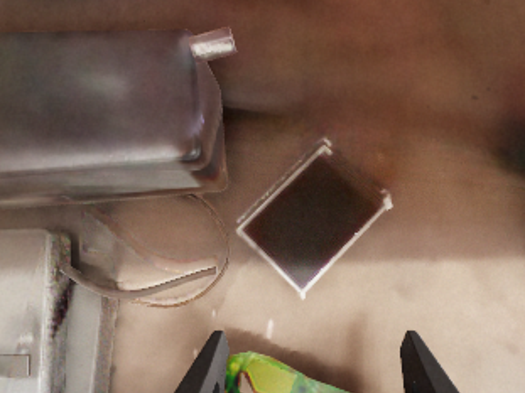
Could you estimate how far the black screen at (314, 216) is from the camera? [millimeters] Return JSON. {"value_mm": 157}
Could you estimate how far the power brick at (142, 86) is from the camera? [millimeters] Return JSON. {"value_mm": 129}
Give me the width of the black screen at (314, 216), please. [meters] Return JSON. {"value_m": 0.058}
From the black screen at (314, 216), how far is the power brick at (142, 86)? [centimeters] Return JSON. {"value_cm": 8.5}
